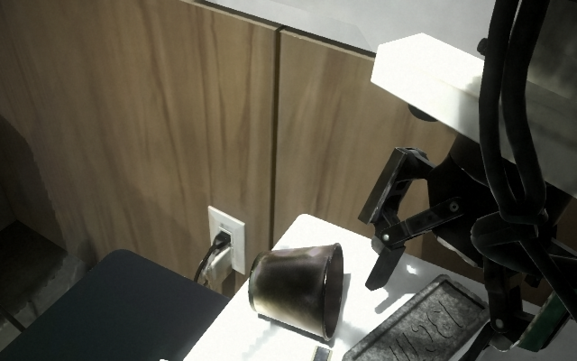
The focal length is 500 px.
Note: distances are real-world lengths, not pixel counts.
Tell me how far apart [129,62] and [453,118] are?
0.698 metres

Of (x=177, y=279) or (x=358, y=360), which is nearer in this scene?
(x=358, y=360)

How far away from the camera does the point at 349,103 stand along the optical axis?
2.045ft

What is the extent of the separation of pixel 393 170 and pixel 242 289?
0.168 m

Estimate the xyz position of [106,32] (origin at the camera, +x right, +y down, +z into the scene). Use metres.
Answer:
(-0.294, -0.240, 0.805)

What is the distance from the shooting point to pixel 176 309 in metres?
0.467

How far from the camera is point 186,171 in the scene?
90.2cm

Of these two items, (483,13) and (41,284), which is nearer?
(483,13)

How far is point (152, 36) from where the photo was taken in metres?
0.752

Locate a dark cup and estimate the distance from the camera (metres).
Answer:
(310,289), 0.351 metres

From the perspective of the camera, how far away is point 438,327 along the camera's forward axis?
368 millimetres

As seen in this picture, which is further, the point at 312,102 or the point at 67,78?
the point at 67,78

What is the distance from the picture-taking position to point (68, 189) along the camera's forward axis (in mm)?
1221

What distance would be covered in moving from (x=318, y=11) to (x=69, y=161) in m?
0.786

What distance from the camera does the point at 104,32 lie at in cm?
80.8

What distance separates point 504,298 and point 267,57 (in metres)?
0.454

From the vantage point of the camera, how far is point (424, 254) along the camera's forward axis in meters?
0.696

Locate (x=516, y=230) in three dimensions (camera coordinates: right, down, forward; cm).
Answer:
(7.1, 1.6, 15.6)
